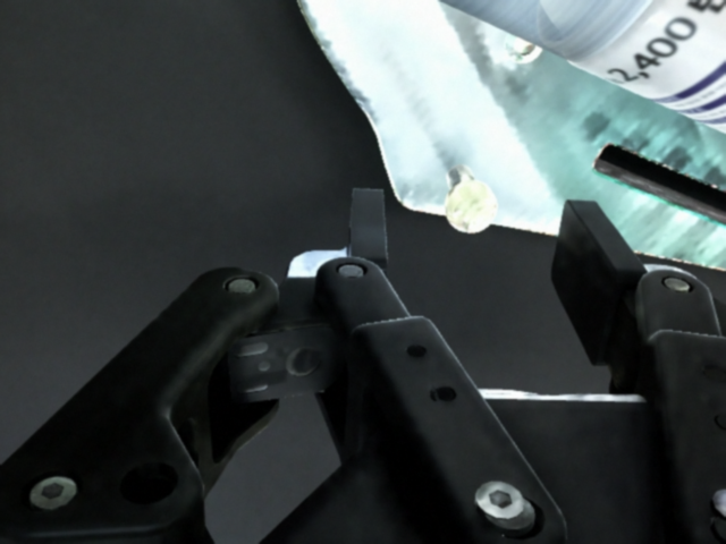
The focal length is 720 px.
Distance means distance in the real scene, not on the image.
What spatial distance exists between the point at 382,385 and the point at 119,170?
167 mm

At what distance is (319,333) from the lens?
121 millimetres

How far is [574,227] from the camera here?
0.518 feet

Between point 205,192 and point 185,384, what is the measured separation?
14.8 cm

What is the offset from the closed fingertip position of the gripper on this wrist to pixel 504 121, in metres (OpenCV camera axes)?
(0.015, -0.032, 0.034)

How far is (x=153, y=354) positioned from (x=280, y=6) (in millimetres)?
140

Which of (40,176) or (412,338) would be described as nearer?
(412,338)

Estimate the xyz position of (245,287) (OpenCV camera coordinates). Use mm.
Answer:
(-19, 2, 118)

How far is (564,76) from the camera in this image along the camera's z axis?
0.200 meters

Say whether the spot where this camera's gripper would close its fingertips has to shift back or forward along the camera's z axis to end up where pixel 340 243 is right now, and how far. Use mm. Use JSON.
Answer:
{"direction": "forward", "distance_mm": 75}

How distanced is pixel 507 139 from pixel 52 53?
0.136 metres

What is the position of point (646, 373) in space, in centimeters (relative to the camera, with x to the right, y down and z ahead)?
(4.2, 1.5, 10.7)

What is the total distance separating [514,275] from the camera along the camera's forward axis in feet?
0.833

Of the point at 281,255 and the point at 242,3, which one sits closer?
the point at 242,3

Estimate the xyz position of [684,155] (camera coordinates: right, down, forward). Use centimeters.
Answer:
(9.4, -3.4, 21.2)

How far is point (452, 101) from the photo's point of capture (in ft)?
0.664

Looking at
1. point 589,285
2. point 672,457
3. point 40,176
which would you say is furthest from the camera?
point 40,176

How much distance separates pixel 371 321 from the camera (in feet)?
0.361

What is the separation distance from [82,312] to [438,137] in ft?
0.464

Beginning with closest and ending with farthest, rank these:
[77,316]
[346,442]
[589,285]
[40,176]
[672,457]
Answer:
[672,457] → [346,442] → [589,285] → [40,176] → [77,316]

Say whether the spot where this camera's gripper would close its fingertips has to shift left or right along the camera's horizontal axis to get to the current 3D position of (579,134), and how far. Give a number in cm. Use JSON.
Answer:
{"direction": "right", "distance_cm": 3.7}

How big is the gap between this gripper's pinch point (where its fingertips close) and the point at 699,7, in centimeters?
6.5

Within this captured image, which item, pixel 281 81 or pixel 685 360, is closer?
pixel 685 360

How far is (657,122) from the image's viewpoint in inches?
8.14

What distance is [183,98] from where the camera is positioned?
0.725ft

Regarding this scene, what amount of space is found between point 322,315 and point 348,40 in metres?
0.100

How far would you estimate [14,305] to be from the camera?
25.5 centimetres
